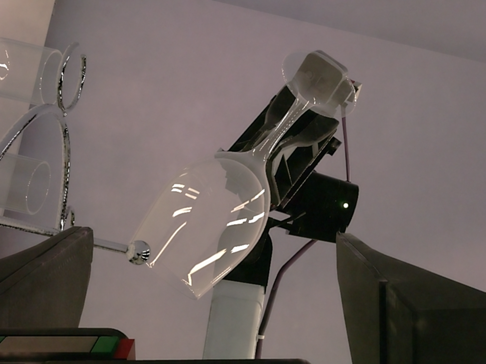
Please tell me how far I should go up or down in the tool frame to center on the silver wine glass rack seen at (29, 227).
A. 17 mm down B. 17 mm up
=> A.
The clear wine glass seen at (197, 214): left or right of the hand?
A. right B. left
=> B.
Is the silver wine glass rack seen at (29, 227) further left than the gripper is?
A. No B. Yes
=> B.
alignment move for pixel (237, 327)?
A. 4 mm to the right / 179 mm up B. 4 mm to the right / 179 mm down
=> B.
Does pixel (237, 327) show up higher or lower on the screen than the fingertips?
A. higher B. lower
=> B.
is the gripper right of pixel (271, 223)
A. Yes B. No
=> B.
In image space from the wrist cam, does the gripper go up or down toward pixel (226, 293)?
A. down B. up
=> A.
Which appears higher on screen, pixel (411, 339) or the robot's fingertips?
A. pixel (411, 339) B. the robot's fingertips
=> B.
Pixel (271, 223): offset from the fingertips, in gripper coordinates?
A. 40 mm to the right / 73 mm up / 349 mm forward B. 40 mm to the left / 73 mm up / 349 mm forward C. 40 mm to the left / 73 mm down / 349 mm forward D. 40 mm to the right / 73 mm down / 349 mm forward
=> D.
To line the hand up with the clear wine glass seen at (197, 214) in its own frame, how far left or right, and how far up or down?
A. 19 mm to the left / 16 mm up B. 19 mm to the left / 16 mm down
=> B.
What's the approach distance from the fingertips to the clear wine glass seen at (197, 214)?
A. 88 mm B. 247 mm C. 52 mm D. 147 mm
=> D.
